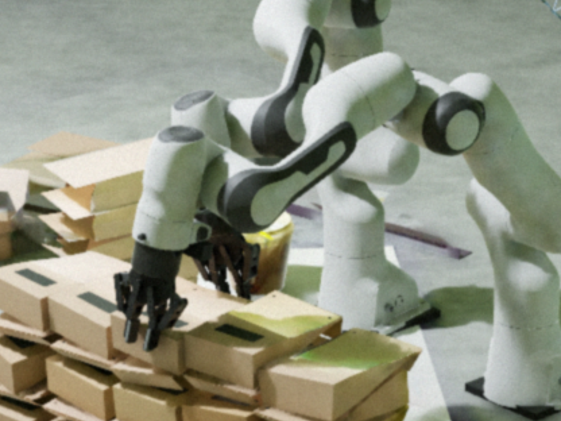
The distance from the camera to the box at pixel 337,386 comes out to 406 cm.
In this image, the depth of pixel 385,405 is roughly 419 cm.
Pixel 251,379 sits 414 cm from the camera.
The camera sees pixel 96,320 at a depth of 431 cm.
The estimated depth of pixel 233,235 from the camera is 438 cm.
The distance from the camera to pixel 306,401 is 409 cm.
